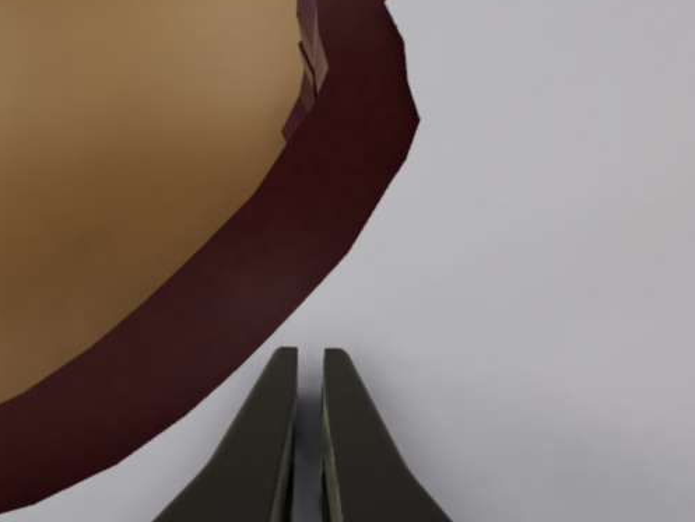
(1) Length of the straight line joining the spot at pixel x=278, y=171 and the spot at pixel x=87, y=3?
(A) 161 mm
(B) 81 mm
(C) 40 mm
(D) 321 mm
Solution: (A) 161 mm
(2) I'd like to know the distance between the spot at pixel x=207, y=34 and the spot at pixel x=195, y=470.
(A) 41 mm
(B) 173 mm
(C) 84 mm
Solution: (B) 173 mm
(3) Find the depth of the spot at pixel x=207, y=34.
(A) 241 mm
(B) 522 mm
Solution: (A) 241 mm
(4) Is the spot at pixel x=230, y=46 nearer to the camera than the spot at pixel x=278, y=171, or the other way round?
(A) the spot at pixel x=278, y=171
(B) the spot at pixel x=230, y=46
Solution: (A) the spot at pixel x=278, y=171
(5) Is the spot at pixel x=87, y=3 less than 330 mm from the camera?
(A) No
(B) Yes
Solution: (B) Yes
